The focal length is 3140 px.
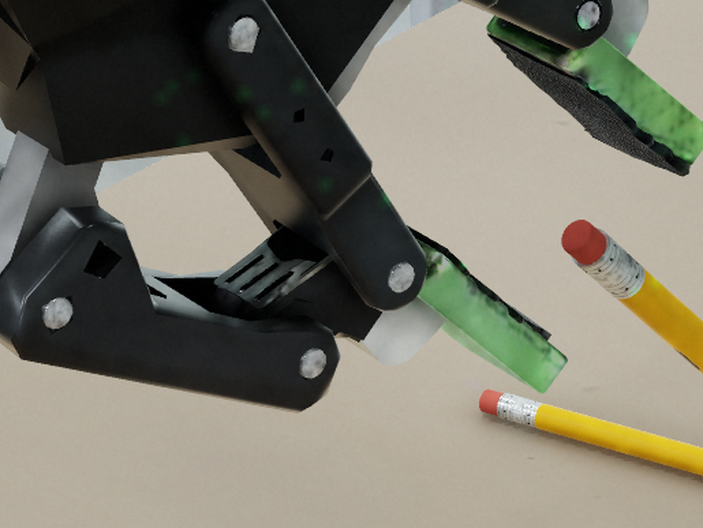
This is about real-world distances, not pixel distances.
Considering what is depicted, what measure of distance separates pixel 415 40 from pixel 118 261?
0.705m

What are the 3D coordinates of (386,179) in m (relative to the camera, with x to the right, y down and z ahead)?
(0.012, -0.028, 1.039)

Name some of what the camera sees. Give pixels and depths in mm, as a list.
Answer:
- yellow pencil (578,239): 527 mm

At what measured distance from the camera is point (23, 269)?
45.2cm

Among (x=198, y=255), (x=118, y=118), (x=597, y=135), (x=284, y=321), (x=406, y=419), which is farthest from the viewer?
(x=198, y=255)

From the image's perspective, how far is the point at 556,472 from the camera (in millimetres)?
857

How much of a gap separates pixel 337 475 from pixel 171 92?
41.1 centimetres

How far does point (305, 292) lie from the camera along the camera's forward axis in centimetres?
48.5

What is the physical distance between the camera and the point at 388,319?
497 millimetres

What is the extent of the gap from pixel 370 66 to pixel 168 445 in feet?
0.955

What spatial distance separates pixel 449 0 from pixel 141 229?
0.728 metres

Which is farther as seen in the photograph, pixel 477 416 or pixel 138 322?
pixel 477 416

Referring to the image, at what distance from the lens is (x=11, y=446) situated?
0.873 m

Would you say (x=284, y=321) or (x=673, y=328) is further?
(x=673, y=328)

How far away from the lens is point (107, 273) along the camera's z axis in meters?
0.455

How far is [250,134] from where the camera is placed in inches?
18.38

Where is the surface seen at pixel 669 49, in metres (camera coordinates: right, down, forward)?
(0.116, -0.078, 1.143)

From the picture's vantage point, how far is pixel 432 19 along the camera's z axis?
1173mm
